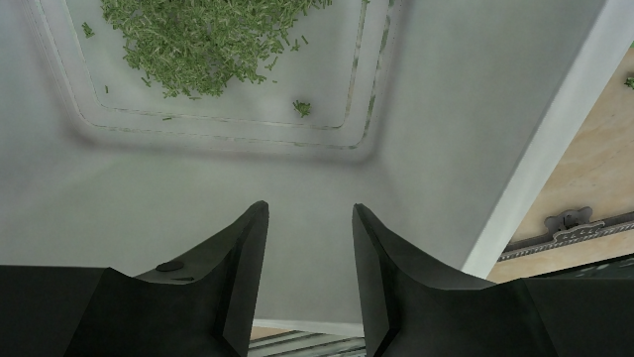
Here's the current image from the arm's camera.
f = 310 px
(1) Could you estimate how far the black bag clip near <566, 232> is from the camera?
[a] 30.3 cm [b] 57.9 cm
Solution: a
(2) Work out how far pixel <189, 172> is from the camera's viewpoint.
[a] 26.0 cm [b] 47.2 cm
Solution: a
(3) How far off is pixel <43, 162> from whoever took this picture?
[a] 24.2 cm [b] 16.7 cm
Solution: a
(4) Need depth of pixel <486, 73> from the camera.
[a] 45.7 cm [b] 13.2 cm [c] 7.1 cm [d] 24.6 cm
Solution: b
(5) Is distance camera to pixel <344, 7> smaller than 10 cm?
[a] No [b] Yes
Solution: a
